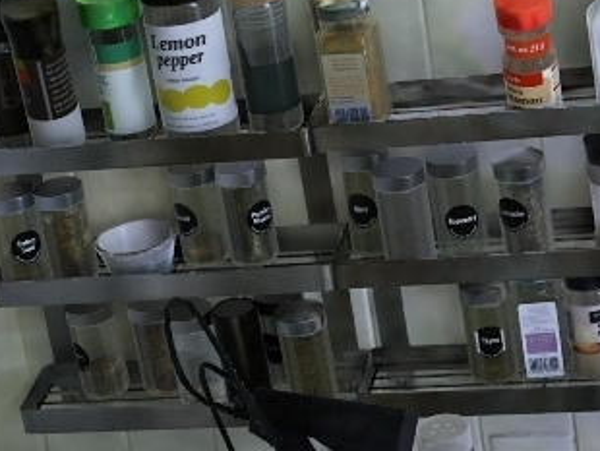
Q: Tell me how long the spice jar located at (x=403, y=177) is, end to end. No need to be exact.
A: approx. 9 cm
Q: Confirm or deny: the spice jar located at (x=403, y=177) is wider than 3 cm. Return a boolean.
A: true
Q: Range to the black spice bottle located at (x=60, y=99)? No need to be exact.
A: approx. 186 cm
